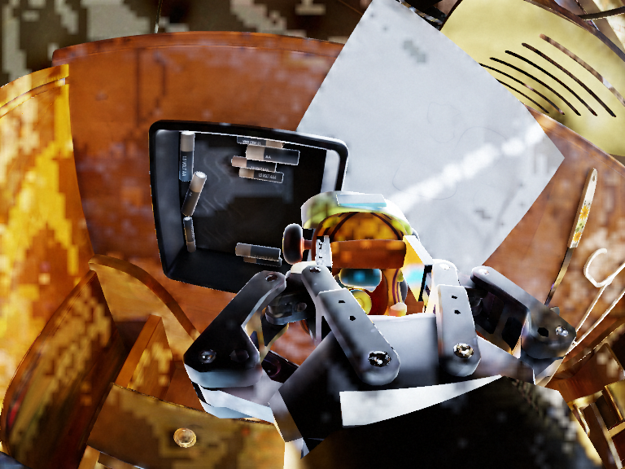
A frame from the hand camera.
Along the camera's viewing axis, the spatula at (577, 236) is 30 cm out.
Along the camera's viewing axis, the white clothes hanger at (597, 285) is 34 cm out.
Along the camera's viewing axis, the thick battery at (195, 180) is 27 cm out.
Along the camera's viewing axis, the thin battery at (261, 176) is 27 cm out.
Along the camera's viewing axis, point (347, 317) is 9 cm out.
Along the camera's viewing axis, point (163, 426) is 22 cm out.
